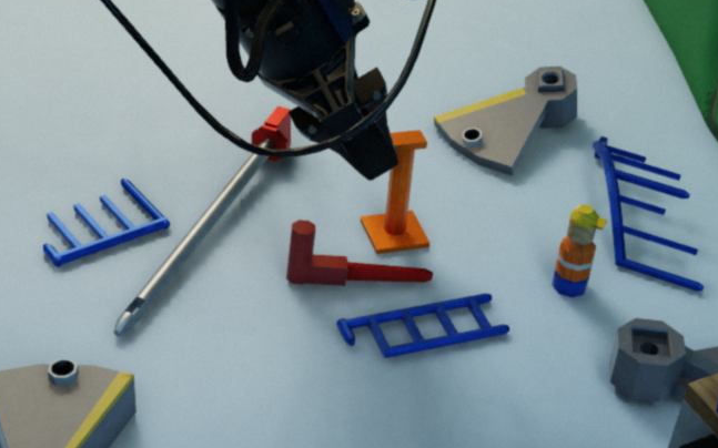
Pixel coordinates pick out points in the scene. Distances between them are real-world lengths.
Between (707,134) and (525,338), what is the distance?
0.959ft

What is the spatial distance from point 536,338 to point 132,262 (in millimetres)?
250

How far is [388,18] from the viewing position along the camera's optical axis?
3.434 ft

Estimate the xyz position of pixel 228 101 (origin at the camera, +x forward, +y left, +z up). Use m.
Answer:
(0.925, 0.096, 0.090)

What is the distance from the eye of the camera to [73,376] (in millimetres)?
645

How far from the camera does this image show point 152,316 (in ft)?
2.40

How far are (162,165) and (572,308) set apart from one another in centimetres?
29.5

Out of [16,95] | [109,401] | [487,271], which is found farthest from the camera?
[16,95]

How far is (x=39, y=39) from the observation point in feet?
3.21

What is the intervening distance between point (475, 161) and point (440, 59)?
5.82 inches

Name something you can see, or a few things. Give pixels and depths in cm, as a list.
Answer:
- stair tread [509, 126]: 89.0 cm
- red toy [332, 272]: 75.8 cm
- guard rail [485, 333]: 73.1 cm
- tie bar [215, 211]: 79.2 cm
- railing [602, 144]: 86.4 cm
- step [62, 416]: 62.8 cm

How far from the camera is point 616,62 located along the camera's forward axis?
1015 millimetres

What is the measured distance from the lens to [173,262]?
754 millimetres

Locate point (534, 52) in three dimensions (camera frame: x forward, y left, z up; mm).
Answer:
(1018, -144, 141)

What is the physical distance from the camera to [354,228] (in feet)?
2.67

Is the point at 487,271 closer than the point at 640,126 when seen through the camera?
Yes

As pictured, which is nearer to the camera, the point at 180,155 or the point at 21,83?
the point at 180,155

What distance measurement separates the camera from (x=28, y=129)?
87.8 centimetres
